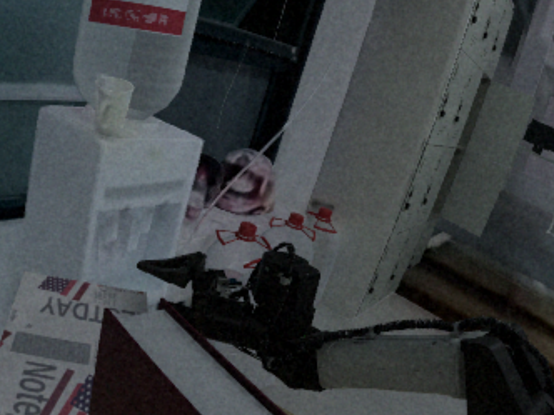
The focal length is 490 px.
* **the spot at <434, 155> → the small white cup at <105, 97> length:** 68.7 inches
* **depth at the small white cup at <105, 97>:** 34.7 inches
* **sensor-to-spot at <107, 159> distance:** 37.3 inches
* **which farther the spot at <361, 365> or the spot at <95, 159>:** the spot at <95, 159>
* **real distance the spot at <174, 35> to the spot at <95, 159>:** 11.9 inches
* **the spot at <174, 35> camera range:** 37.6 inches
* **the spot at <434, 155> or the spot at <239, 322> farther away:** the spot at <434, 155>
